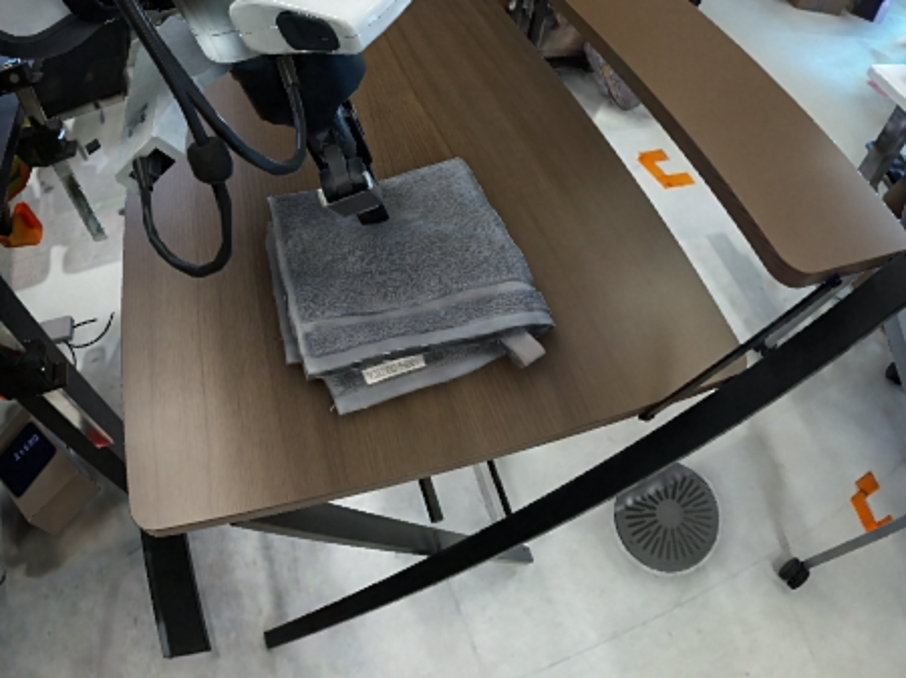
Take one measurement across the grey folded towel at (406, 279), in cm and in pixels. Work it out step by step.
Physical size ≈ 17.6 cm
Edge pixels: (278, 313), (519, 250)
Size in the image = √((519 - 278)² + (313 - 250)²) = 249 px
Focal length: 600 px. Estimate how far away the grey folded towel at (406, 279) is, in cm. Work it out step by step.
Depth = focal length × physical size / size in the image = 600 × 17.6 / 249 = 42.4 cm
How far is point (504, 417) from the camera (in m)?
0.379
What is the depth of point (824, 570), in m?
0.979
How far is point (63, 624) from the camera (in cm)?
87.0
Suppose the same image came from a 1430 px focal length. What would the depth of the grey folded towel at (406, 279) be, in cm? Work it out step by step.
Depth = focal length × physical size / size in the image = 1430 × 17.6 / 249 = 101.1 cm
